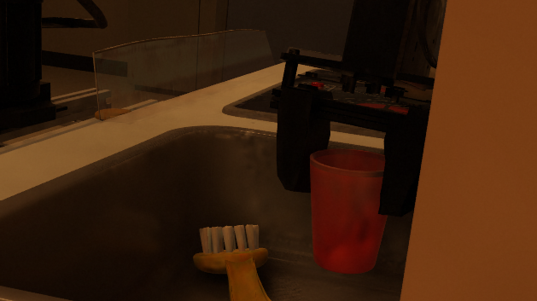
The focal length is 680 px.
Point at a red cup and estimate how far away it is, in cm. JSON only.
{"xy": [349, 187], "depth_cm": 30.6}
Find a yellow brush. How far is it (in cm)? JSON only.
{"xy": [241, 286], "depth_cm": 34.7}
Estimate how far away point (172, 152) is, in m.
0.36
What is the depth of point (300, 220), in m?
0.41
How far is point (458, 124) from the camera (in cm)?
11.2
